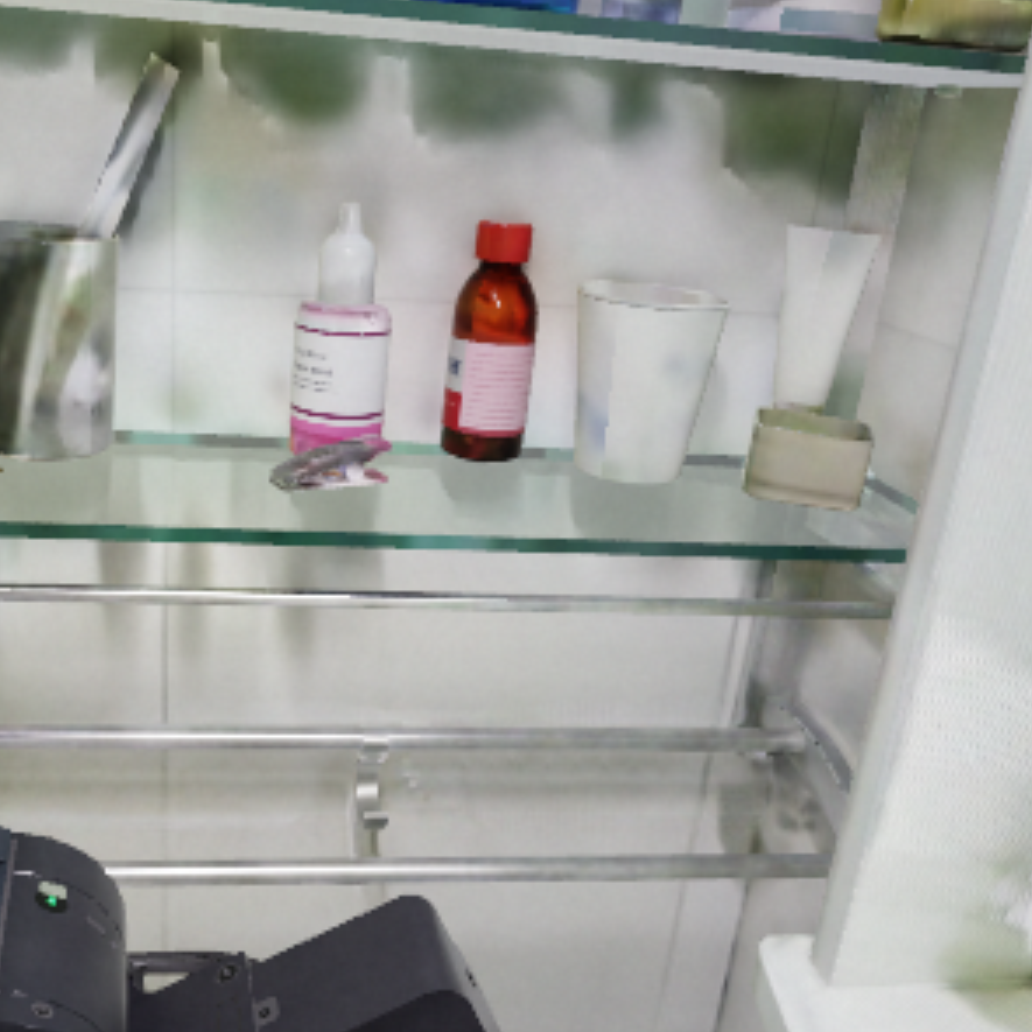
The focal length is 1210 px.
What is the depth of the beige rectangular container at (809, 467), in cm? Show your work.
Actual size ≈ 4.9 cm
Edge pixels: (749, 450), (867, 469)
Size in pixels = √((867 - 749)² + (469 - 450)²) = 120 px
Distance from the camera = focal length · actual size / size in pixels = 1210 · 4.9 / 120 = 49.4 cm
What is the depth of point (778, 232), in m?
0.58
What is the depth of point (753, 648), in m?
0.67
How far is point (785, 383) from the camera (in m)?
0.56
